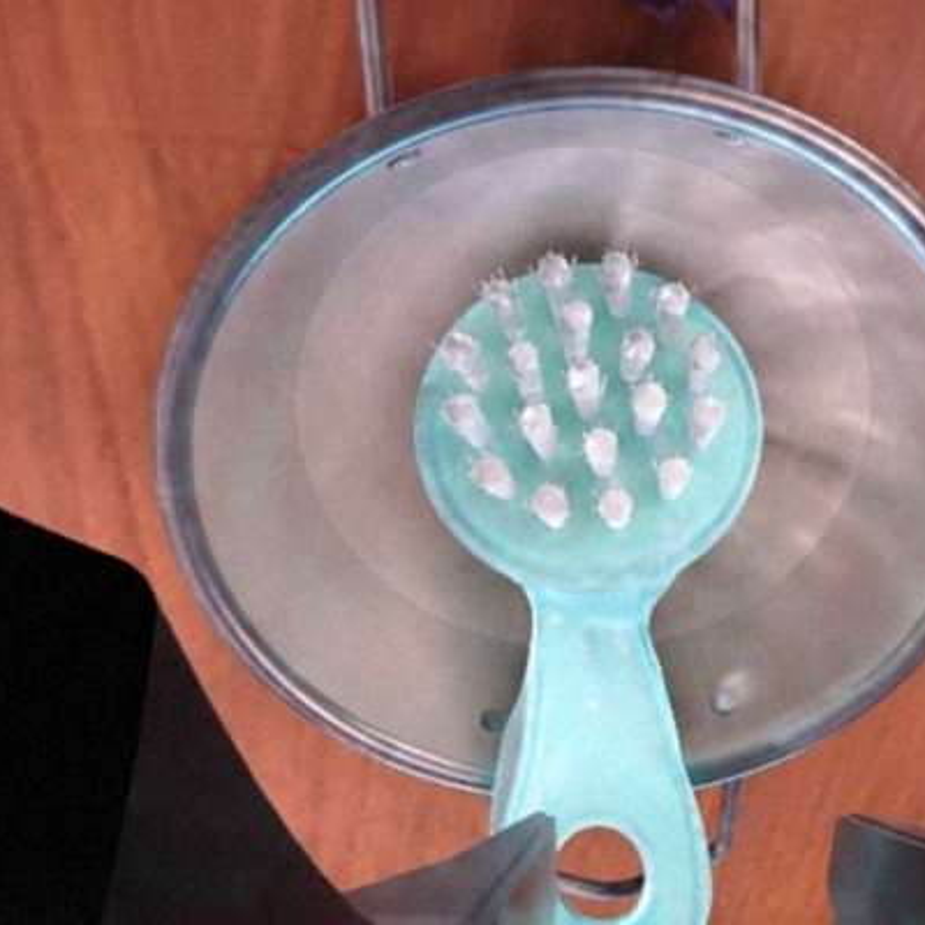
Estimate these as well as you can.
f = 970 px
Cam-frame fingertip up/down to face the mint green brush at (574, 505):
Up.
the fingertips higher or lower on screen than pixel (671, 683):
Lower.
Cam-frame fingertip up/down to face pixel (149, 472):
Up.
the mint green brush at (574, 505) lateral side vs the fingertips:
Left.
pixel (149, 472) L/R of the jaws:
Left.
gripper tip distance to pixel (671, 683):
3.5 centimeters.
